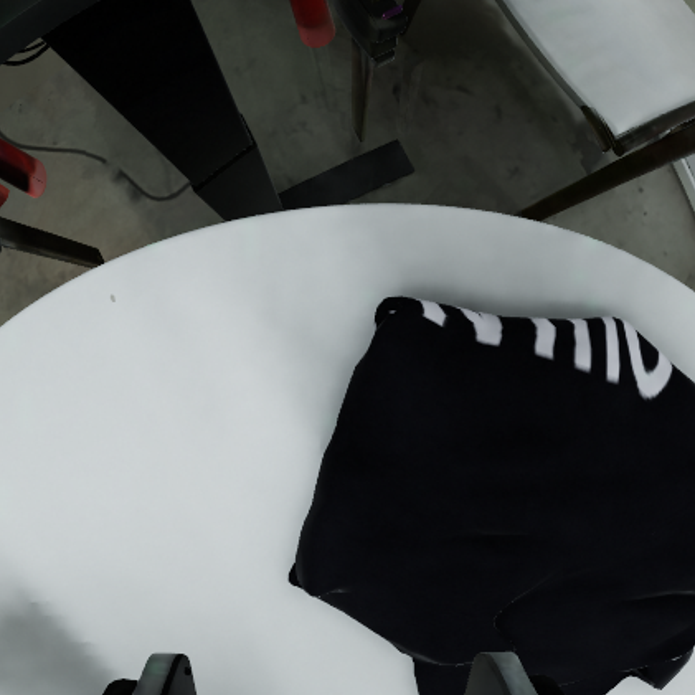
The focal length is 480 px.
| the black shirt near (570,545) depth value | 20.9 cm |
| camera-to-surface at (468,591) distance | 21.1 cm |
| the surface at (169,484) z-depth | 22.4 cm |
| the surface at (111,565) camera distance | 22.5 cm |
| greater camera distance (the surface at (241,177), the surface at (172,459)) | The surface at (241,177) |
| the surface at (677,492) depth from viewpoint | 20.3 cm |
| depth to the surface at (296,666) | 23.3 cm |
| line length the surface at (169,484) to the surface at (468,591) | 15.9 cm |
